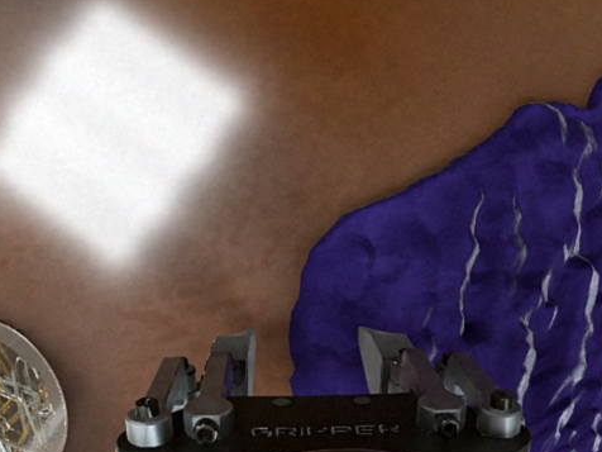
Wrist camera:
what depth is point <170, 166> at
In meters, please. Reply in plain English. The camera is separated from point <170, 166> by 0.227 m.
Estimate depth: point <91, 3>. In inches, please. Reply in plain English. Point <91, 3> lies at roughly 8.6 in from the camera.
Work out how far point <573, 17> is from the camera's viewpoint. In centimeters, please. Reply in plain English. The z-distance from the camera to point <573, 17> is 22.5 cm.
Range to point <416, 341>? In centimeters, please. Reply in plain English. Looking through the camera, point <416, 341> is about 23.3 cm away.
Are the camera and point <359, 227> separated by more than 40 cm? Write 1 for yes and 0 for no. 0
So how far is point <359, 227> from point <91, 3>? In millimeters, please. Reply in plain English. The direct distance between point <359, 227> and point <91, 3> works out to 145 mm.
